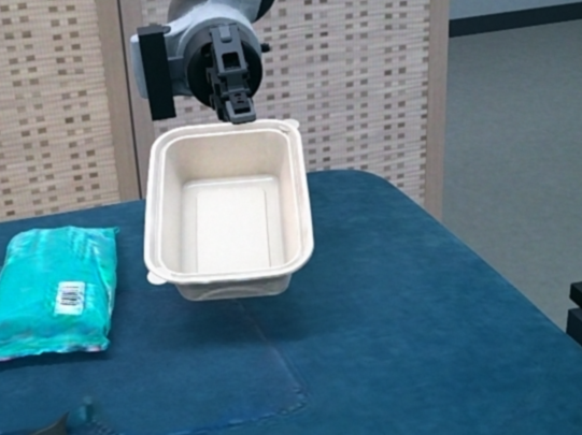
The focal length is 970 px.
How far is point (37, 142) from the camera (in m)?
1.339
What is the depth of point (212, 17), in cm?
95.9
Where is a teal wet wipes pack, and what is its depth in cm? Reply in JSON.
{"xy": [32, 303], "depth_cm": 73.1}
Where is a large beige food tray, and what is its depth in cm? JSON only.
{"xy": [252, 226], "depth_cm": 79.9}
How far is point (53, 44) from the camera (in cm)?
129.1
